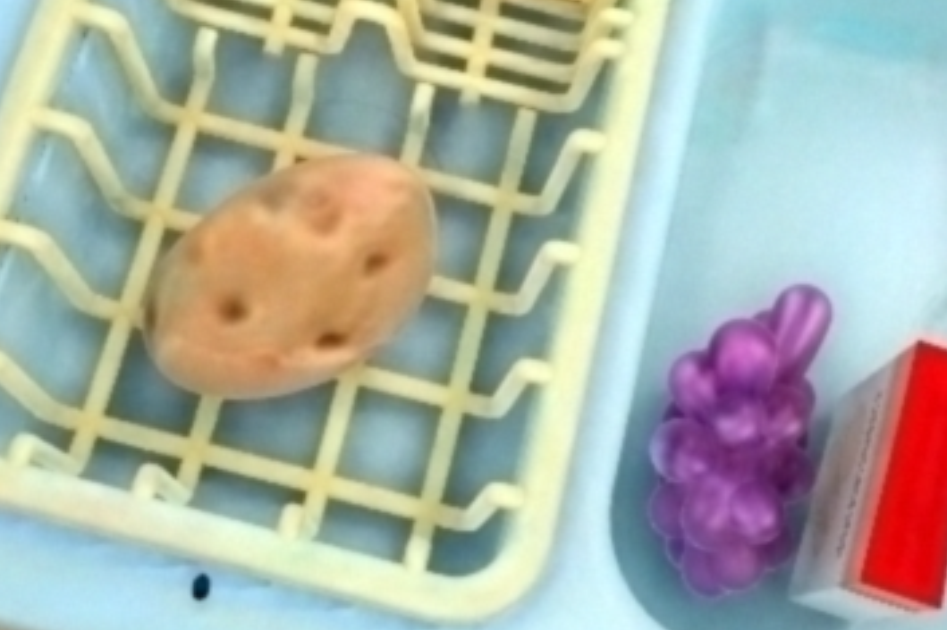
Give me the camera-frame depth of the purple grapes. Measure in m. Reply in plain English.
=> It's 0.346 m away.
